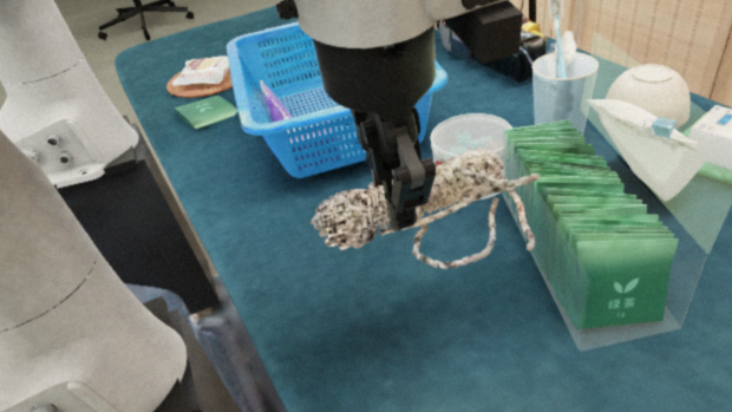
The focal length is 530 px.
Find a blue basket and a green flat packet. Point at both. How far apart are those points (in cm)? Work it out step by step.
Blue basket: at (237, 51), depth ≈ 83.3 cm
Green flat packet: at (191, 112), depth ≈ 89.6 cm
Difference in the image plane ≈ 12.7 cm
Depth difference = 89.6 − 83.3 = 6.3 cm
Total distance = √(difference in the image plane² + depth difference²) = √(12.7² + 6.3²) = 14.2 cm
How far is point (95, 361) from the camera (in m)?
0.418
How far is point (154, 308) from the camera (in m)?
0.564
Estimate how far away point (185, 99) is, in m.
0.965
